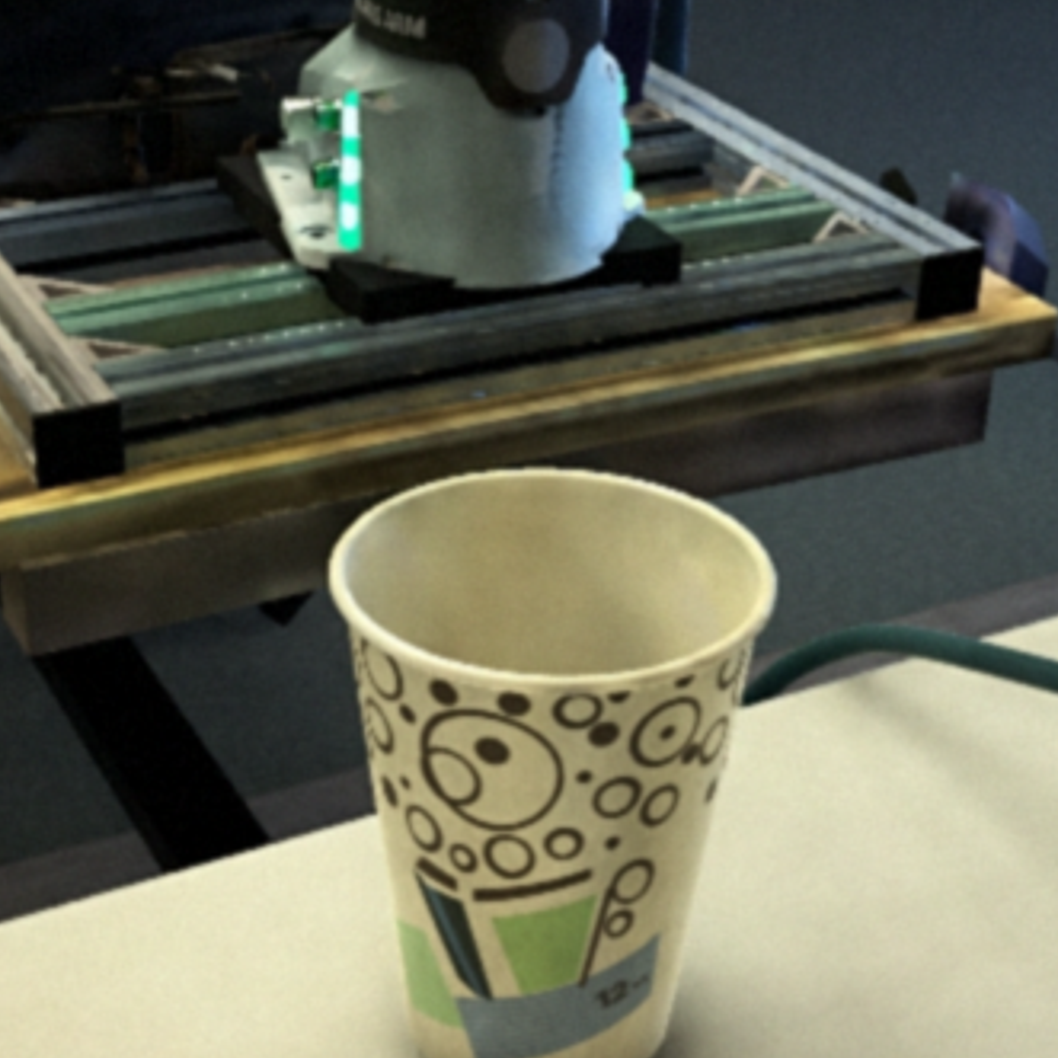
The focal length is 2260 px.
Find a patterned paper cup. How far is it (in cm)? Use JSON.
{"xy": [557, 816], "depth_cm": 43.6}
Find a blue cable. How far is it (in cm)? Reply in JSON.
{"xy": [874, 637], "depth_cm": 61.7}
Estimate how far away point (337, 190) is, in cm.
110.7
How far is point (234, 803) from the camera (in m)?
1.79
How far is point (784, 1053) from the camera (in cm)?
49.9
